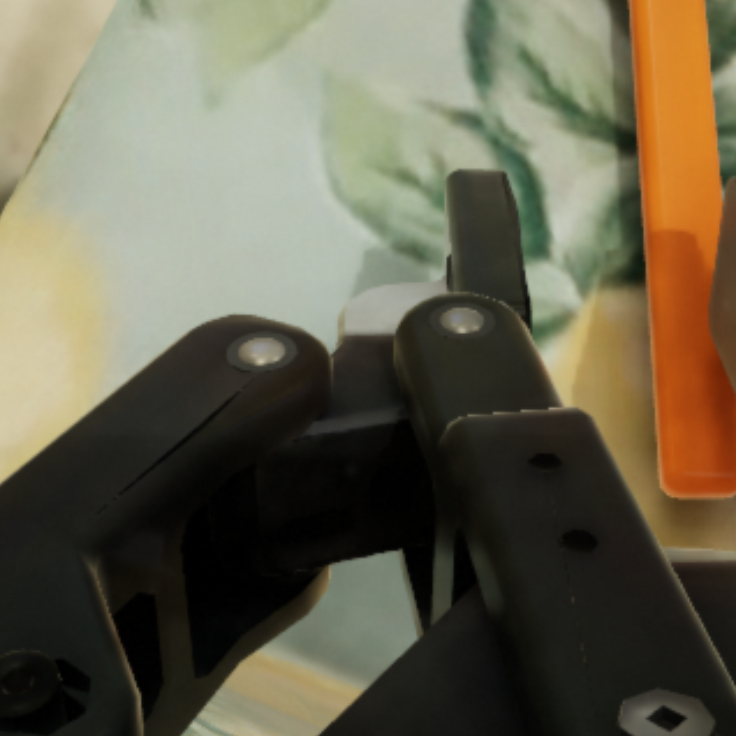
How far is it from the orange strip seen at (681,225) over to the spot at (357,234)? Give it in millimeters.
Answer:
Around 47 mm.
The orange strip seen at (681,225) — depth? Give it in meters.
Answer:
Around 0.19 m.
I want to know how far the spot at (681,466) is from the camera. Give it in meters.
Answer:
Around 0.18 m.
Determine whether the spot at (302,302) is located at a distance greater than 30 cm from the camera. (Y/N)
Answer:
N.
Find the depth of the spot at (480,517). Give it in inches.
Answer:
Around 4 in.
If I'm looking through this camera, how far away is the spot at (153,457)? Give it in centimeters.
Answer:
Around 11 cm.
